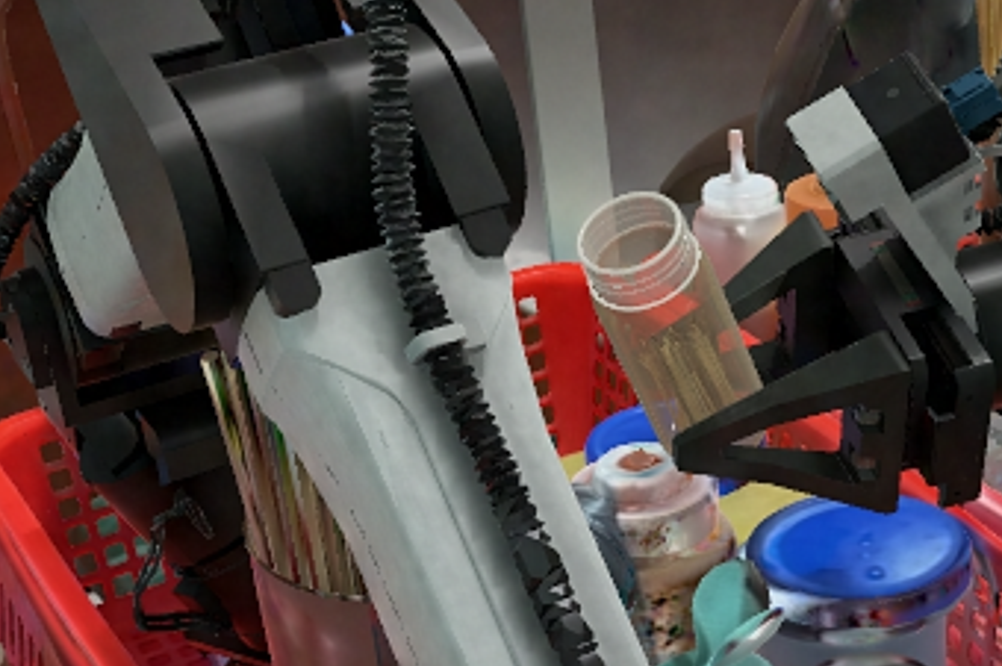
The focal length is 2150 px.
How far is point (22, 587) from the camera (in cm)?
90.7
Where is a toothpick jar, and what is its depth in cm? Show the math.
Position in the image: (694, 343)
Edge pixels: (609, 200), (715, 412)
Size in the image = sqrt((715 - 609)^2 + (412 - 200)^2) = 237 px
True size: about 7.8 cm
Depth = focal length * true size / size in the image = 2150 * 7.8 / 237 = 70.8 cm
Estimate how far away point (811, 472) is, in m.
0.720
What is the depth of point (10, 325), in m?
0.768
